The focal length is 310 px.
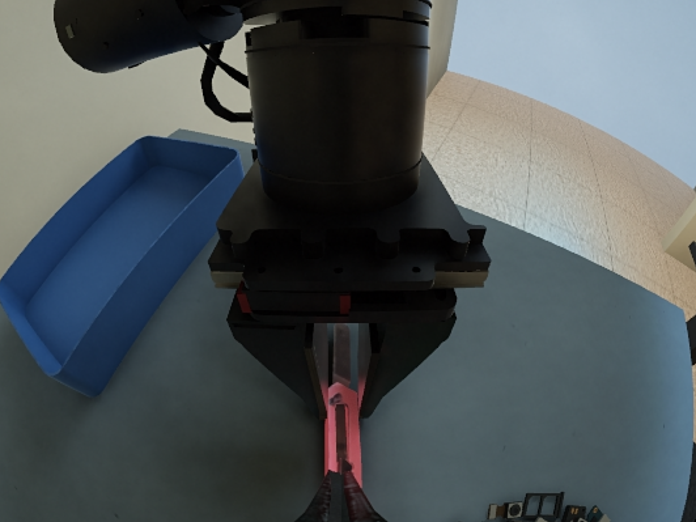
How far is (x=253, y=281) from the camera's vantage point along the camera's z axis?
75 millimetres

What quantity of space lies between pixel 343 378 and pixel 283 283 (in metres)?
0.092

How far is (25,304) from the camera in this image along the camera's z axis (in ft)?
0.505

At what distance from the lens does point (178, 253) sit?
7.00 inches

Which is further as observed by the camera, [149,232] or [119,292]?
[149,232]

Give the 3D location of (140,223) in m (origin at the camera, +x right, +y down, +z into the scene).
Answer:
(-0.170, -0.030, 0.213)

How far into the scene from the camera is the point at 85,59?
0.067m

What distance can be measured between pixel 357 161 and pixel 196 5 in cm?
6.8

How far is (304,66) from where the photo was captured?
0.205 ft

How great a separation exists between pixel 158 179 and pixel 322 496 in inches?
11.23

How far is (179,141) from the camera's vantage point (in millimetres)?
226

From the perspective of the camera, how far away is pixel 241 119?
13.7 cm

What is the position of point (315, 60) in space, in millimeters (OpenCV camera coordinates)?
(-7, -46, 61)

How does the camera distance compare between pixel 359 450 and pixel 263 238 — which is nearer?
pixel 263 238

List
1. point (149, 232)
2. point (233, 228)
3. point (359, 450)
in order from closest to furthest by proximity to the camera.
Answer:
point (233, 228) < point (359, 450) < point (149, 232)

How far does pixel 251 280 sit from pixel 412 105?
6.3cm

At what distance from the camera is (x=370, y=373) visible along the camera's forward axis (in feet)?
0.347

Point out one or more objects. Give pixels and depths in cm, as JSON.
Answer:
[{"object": "blue tray", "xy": [147, 196], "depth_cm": 23.3}]
